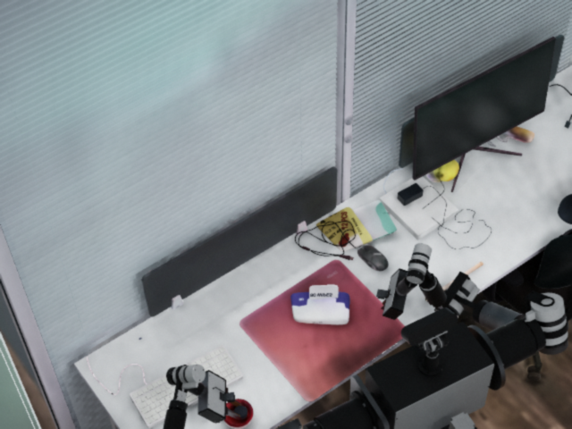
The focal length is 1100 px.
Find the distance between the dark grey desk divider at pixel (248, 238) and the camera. about 12.6 feet
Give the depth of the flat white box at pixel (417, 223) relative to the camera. about 13.2 feet
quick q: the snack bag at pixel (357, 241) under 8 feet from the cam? no
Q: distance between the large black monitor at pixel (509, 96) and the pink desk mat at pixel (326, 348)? about 3.8 feet
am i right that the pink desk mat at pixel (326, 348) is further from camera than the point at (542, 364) no
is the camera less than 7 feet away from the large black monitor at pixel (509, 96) no
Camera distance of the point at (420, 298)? about 12.6 feet
